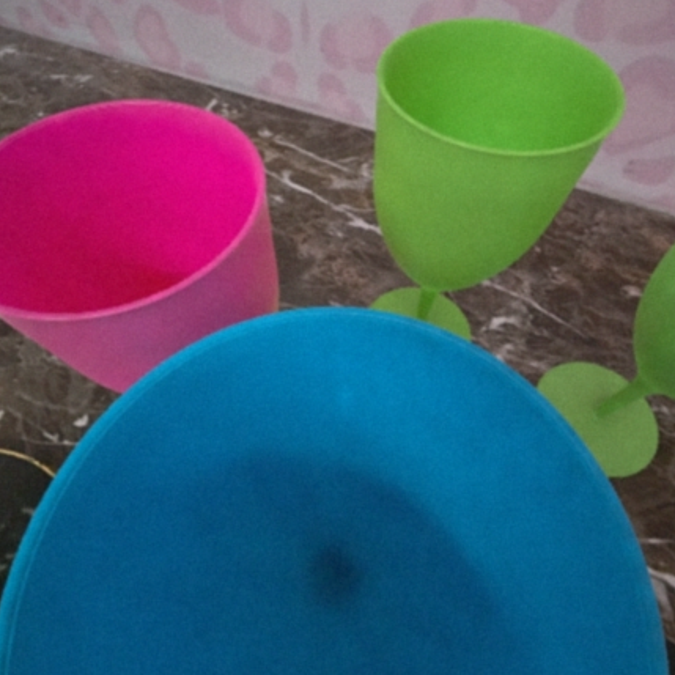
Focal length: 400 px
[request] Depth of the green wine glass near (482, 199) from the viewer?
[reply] I'd estimate 13.3 centimeters.
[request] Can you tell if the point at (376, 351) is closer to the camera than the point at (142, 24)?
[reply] yes
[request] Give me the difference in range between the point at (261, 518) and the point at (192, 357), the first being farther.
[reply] The point at (261, 518) is farther by 5.6 centimeters.
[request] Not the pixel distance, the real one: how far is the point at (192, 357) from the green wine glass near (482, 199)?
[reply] Around 10.8 centimeters, point to point.
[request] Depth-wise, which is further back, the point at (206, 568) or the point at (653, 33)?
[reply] The farther one is the point at (653, 33).
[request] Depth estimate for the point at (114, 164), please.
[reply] 14.3 centimeters.
